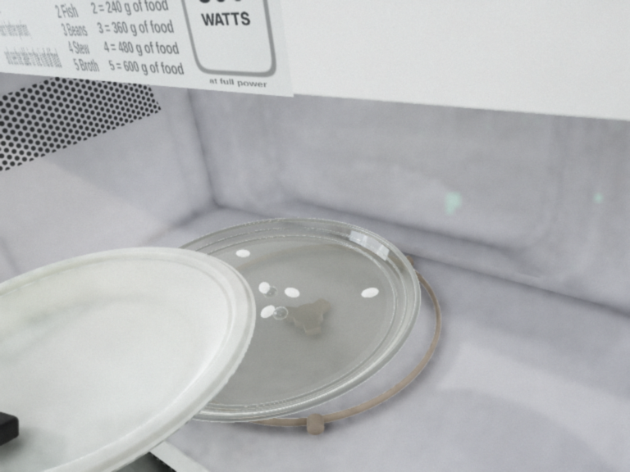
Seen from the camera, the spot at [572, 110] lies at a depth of 8.3 cm.
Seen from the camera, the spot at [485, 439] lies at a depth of 27.7 cm.
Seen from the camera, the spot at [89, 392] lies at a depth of 20.0 cm.
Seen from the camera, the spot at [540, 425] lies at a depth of 28.1 cm.
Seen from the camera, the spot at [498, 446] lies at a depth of 27.3 cm.
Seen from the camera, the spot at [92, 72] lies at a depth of 16.0 cm.
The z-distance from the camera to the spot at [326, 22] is 10.2 cm.
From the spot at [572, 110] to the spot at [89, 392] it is 19.4 cm.
